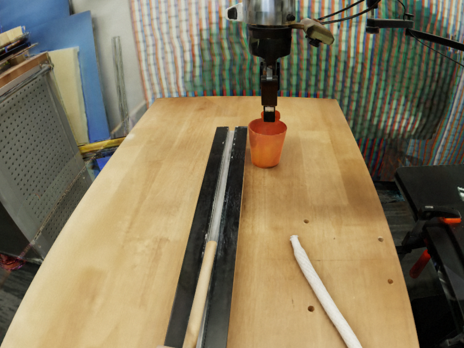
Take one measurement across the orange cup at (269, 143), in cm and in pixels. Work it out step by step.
Physical size: about 6.8 cm
Edge pixels: (249, 142), (283, 145)
Size in pixels = sqrt((283 - 249)^2 + (145 - 142)^2) = 34 px
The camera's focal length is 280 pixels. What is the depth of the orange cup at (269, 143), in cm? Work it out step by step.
Distance = focal length * physical size / size in pixels = 280 * 6.8 / 34 = 56.0 cm
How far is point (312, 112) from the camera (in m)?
0.774
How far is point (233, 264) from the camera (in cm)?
33.7
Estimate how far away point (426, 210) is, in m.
0.405
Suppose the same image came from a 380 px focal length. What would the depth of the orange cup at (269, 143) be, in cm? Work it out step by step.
Distance = focal length * physical size / size in pixels = 380 * 6.8 / 34 = 76.0 cm
